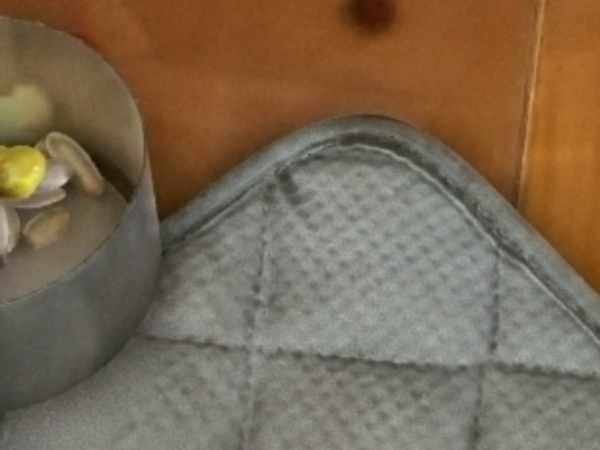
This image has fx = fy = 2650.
Q: Find out if the yellow jelly sweet at column 4, row 163 is farther than 0.9m from the camera
(yes/no)
A: no
Q: Need depth of the largest metal measuring cup at column 30, row 357 from the camera. I need it in meters. Number only.
A: 0.58
Q: What distance is there between the largest metal measuring cup at column 30, row 357 and the yellow jelly sweet at column 4, row 163? I need it in meters. Number only.
A: 0.06
Q: In this picture, how far from the camera is the pumpkin seed at column 90, row 179? I need it in meters. Number only.
A: 0.63
Q: I'd like the distance from the camera to the point at column 338, row 194. I need it in meters. Number only.
A: 0.63
